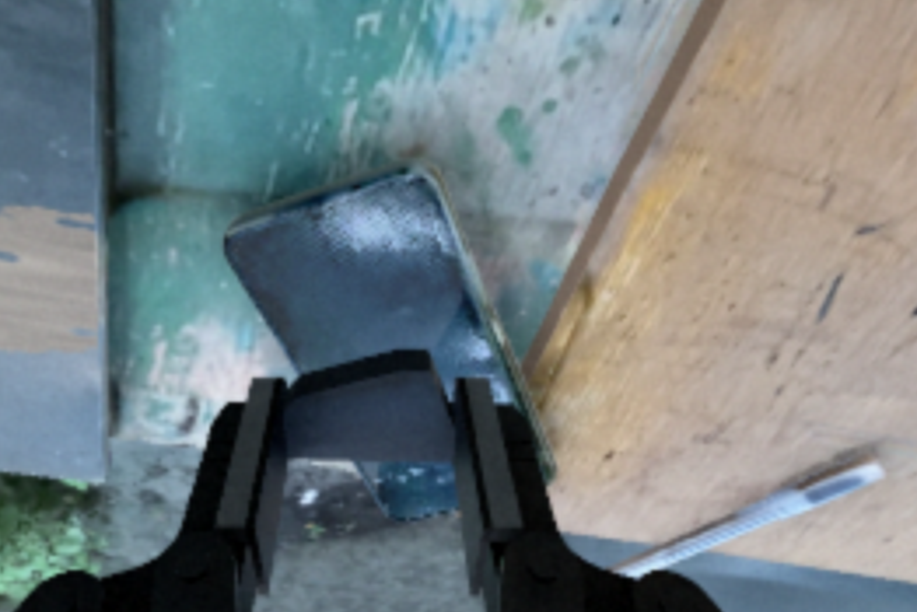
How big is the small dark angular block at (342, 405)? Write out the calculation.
True span ≈ 3.5 cm
Opposite edges: (283, 405), (450, 405)
Apparent span = 450 − 283 = 167 px
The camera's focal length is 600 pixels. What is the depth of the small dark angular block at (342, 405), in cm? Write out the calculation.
Distance from the camera = focal length × true span ÷ apparent span = 600 × 3.5 ÷ 167 = 12.6 cm
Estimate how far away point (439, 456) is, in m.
0.133
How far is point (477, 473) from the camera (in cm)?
10.6
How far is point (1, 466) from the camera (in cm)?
25.4
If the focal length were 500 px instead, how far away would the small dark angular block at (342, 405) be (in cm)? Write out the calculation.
Distance from the camera = focal length × true span ÷ apparent span = 500 × 3.5 ÷ 167 = 10.5 cm
